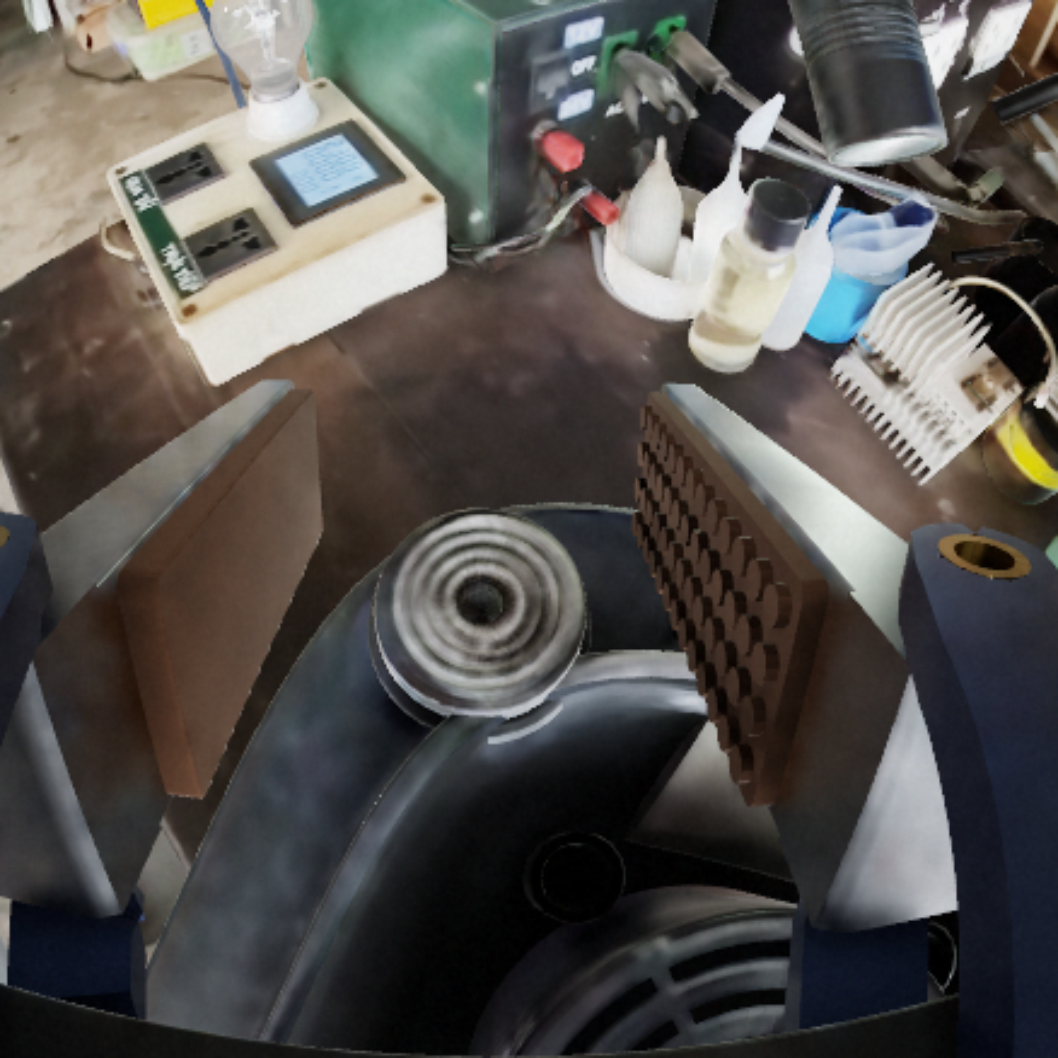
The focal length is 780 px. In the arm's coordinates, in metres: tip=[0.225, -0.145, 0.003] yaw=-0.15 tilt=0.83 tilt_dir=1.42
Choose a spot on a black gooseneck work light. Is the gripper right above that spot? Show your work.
Black gooseneck work light: pixel (844, 32)
Where the gripper would land: (475, 547)
Error right in the image: about 0.098 m
Error up in the image: about 0.137 m
Image right, in the arm's axes = (cos(yaw), sin(yaw)) = (cos(-0.15), sin(-0.15)) = (0.989, -0.149)
Image up, in the arm's axes = (-sin(yaw), cos(yaw)) = (0.149, 0.989)
Move = error right * image right + error up * image up = 0.098 * (0.989, -0.149) + 0.137 * (0.149, 0.989) = (0.117, 0.121) m
New position = tip + move = (0.225, -0.145) + (0.117, 0.121) = (0.342, -0.024) m
Distance to move = sqrt(0.117^2 + 0.121^2) = 0.168 m
Lined up (within 0.02 m)? 0.168 >= 0.02, so no
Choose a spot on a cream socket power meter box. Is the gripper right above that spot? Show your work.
Cream socket power meter box: pixel (254, 247)
Where the gripper would land: (475, 547)
Error right in the image: about -0.121 m
Error up in the image: about 0.242 m
Image right, in the arm's axes = (cos(yaw), sin(yaw)) = (cos(-0.15), sin(-0.15)) = (0.989, -0.149)
Image up, in the arm's axes = (-sin(yaw), cos(yaw)) = (0.149, 0.989)
Move = error right * image right + error up * image up = -0.121 * (0.989, -0.149) + 0.242 * (0.149, 0.989) = (-0.084, 0.257) m
New position = tip + move = (0.225, -0.145) + (-0.084, 0.257) = (0.141, 0.112) m
Distance to move = sqrt((-0.084)^2 + 0.257^2) = 0.270 m
Lined up (within 0.02 m)? 0.270 >= 0.02, so no
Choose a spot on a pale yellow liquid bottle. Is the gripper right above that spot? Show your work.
Pale yellow liquid bottle: pixel (762, 228)
Where the gripper would land: (475, 547)
Error right in the image: about 0.132 m
Error up in the image: about 0.213 m
Image right, in the arm's axes = (cos(yaw), sin(yaw)) = (cos(-0.15), sin(-0.15)) = (0.989, -0.149)
Image up, in the arm's axes = (-sin(yaw), cos(yaw)) = (0.149, 0.989)
Move = error right * image right + error up * image up = 0.132 * (0.989, -0.149) + 0.213 * (0.149, 0.989) = (0.162, 0.191) m
New position = tip + move = (0.225, -0.145) + (0.162, 0.191) = (0.387, 0.046) m
Distance to move = sqrt(0.162^2 + 0.191^2) = 0.250 m
Lined up (within 0.02 m)? 0.250 >= 0.02, so no
